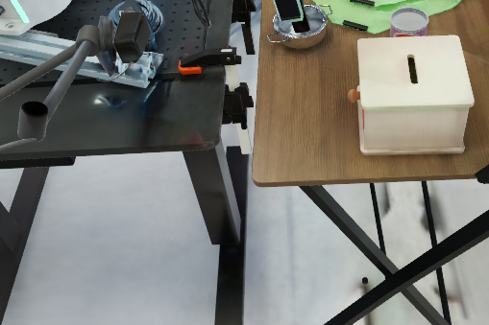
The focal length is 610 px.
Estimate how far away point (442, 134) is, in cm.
89.9
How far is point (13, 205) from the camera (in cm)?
177.8
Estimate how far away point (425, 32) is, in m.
1.06
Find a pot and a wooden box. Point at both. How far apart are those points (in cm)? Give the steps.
Pot: at (297, 43), depth ≈ 110.0 cm
Wooden box: at (392, 100), depth ≈ 85.9 cm
Offset in the image plane ≈ 16.9 cm
Depth offset = 110.0 - 85.9 = 24.1 cm
Straight-line distance = √(offset in the image plane² + depth offset²) = √(16.9² + 24.1²) = 29.4 cm
